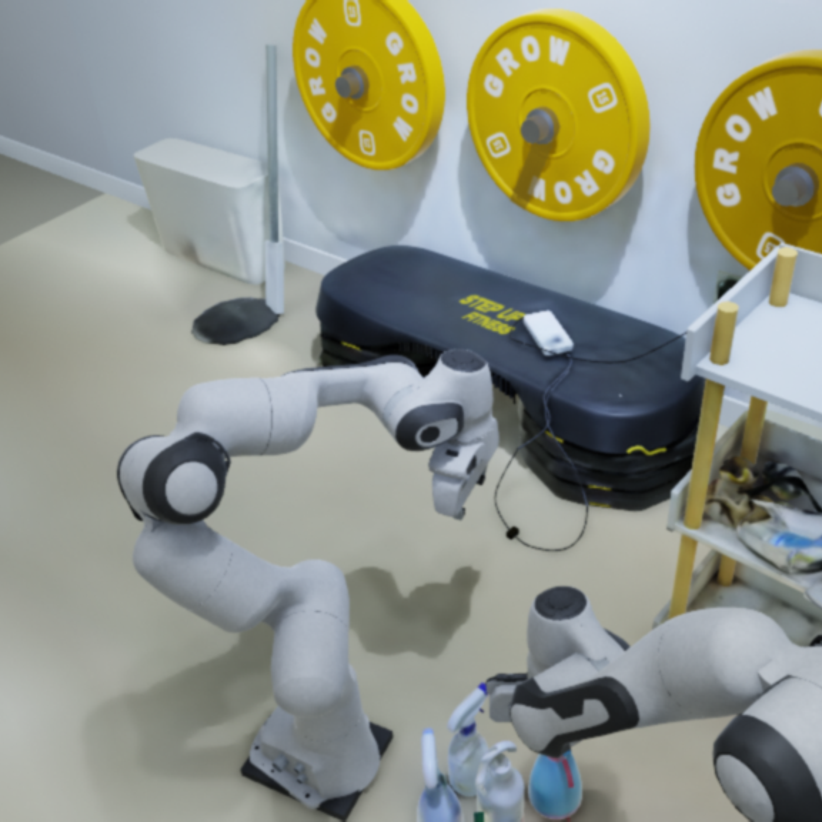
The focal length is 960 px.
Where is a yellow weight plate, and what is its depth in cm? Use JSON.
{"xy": [548, 53], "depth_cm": 195.6}
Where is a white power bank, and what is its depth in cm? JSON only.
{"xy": [548, 336], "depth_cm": 212.3}
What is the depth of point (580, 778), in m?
1.522
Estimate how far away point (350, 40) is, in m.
2.270
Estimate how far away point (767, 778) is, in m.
0.820
